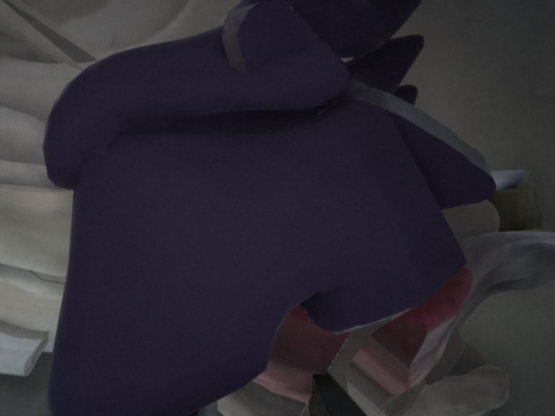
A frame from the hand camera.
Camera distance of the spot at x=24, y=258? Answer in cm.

9.5 centimeters

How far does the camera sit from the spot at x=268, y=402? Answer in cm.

10.7 centimeters

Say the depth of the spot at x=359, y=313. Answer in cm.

6.0 centimeters

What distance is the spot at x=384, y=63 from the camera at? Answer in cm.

10.9 centimeters

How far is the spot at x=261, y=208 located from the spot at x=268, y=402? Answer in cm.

7.0 centimeters

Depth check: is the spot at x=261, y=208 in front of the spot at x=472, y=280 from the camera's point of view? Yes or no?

Yes

